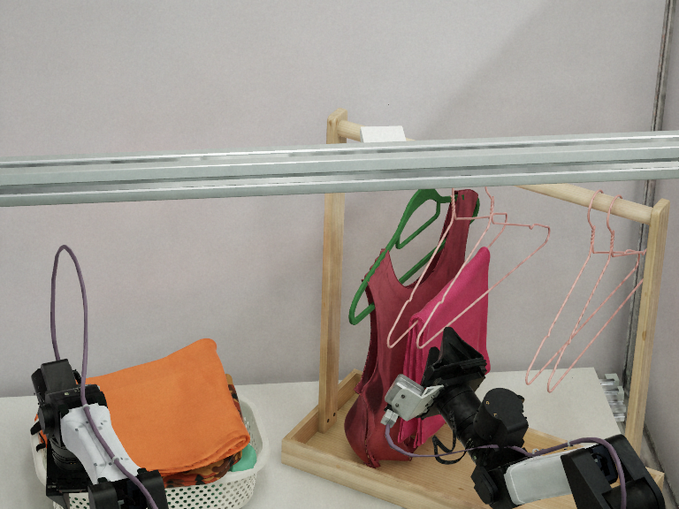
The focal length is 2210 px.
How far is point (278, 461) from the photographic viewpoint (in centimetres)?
353.8

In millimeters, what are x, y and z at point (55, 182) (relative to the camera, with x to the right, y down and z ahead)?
(-295, -75, 2295)

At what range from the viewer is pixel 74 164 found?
2320 millimetres

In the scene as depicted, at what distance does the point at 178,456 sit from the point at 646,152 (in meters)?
1.176

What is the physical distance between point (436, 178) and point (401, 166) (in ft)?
0.136

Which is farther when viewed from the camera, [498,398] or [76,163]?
[498,398]

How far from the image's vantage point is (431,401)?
311.4cm

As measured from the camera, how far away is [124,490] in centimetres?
275.2

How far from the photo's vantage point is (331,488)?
3.481 metres

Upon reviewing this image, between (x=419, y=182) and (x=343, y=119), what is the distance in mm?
986

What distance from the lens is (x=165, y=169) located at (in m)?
2.304

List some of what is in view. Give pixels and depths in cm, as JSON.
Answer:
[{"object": "green cloth", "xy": [247, 454], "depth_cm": 336.9}, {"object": "pink hanger", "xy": [592, 231], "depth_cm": 317.7}, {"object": "green hanger", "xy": [423, 195], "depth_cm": 330.6}]

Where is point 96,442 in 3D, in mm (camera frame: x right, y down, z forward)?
(-309, 239, 2813)

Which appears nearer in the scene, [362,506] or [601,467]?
[601,467]

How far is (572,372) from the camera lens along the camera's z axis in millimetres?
3779

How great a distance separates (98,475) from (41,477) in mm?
607

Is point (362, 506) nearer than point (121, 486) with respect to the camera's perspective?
No

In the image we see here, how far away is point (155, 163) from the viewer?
7.583ft
